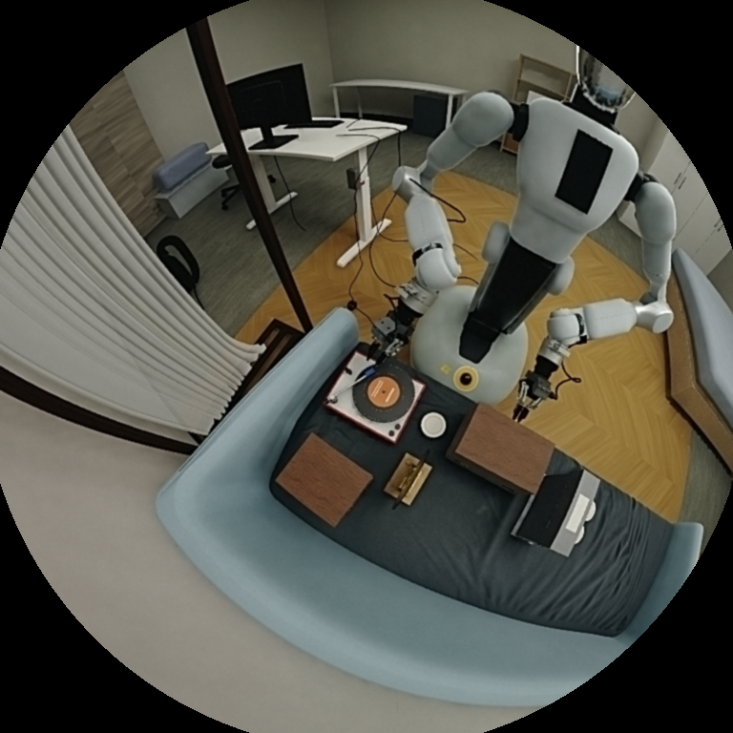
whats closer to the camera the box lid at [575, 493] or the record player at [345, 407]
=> the box lid
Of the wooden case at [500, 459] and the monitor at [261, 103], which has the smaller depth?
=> the wooden case
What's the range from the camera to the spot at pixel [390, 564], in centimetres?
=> 62.4 centimeters
